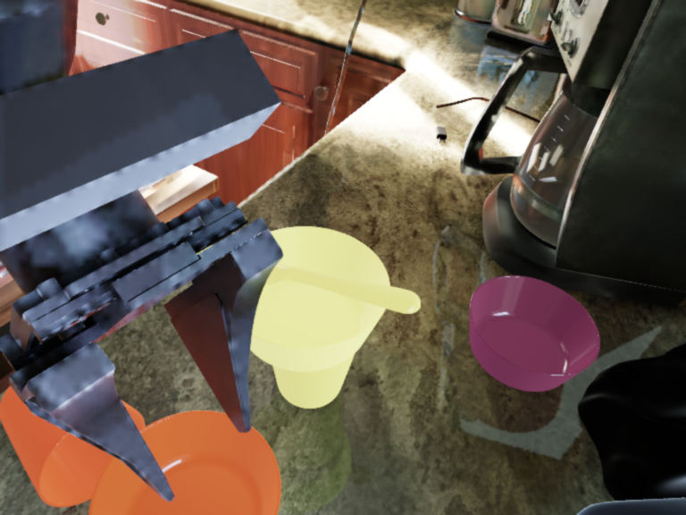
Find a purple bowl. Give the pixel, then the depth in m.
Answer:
[543, 340], 0.517 m

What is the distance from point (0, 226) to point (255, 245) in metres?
0.090

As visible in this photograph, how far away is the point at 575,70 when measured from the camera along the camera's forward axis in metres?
0.446

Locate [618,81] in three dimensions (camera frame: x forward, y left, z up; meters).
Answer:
(0.429, -0.232, 0.147)

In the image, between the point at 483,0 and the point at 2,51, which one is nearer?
the point at 2,51

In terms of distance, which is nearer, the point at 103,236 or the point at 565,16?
the point at 103,236

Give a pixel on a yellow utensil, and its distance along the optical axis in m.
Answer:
(409, 305), 0.348 m

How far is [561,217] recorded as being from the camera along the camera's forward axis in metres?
0.547

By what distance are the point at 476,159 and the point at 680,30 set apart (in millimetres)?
259

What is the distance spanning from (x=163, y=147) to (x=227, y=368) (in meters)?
0.134

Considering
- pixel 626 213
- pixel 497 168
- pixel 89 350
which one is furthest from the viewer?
pixel 497 168

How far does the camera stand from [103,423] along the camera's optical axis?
7.20 inches

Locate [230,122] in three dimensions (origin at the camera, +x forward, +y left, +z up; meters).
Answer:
(0.142, 0.031, 0.038)

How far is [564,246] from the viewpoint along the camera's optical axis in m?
0.538

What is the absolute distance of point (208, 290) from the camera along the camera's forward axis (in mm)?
214

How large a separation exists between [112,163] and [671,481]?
459 millimetres

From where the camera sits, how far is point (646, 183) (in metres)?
0.475

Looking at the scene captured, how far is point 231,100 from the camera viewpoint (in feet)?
0.474

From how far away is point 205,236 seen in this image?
0.187m
